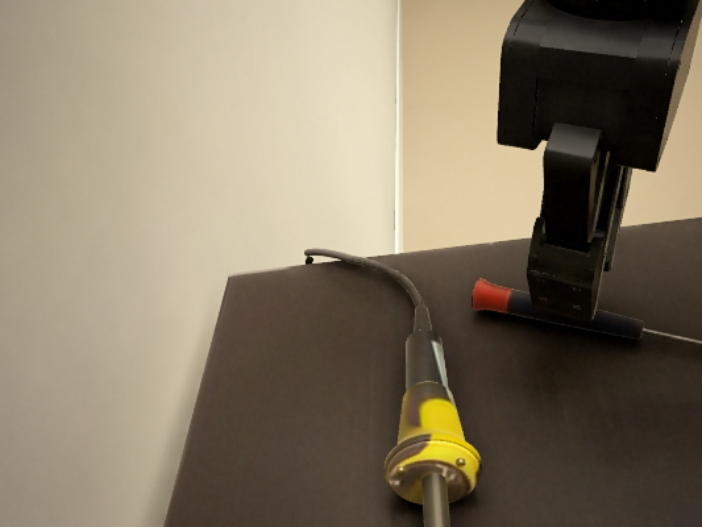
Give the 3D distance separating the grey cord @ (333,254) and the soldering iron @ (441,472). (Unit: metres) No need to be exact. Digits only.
0.17
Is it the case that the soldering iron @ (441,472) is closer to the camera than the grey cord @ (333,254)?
yes
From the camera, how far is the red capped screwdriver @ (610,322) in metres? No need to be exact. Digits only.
0.32
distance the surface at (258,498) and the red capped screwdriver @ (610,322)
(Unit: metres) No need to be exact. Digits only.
0.17
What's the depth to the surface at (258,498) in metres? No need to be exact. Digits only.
0.30
